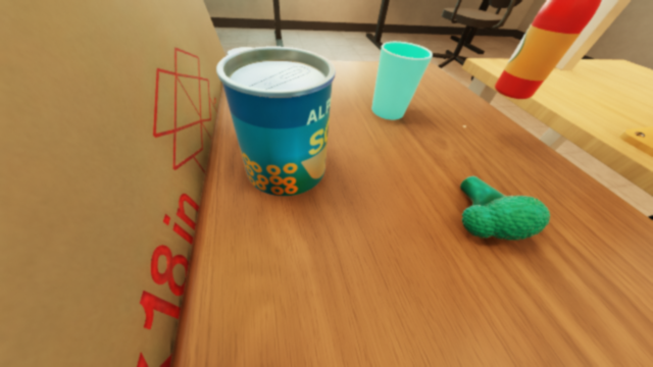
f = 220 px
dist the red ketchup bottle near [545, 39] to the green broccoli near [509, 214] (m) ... 0.141
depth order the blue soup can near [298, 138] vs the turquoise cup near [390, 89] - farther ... turquoise cup
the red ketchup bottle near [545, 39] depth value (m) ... 0.165
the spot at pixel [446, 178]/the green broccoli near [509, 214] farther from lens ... spot at pixel [446, 178]
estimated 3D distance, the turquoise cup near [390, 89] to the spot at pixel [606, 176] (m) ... 1.963
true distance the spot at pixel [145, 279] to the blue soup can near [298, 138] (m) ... 0.100
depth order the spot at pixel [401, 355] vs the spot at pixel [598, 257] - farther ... spot at pixel [598, 257]
